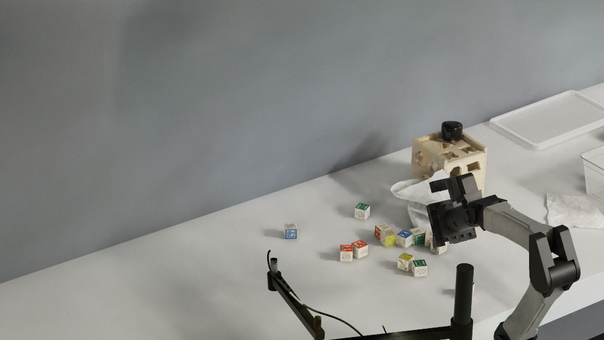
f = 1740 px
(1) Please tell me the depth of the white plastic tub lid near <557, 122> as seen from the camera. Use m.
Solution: 4.94 m
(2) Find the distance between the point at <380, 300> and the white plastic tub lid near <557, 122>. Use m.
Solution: 1.06 m
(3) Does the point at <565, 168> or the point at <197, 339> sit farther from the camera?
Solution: the point at <565, 168>
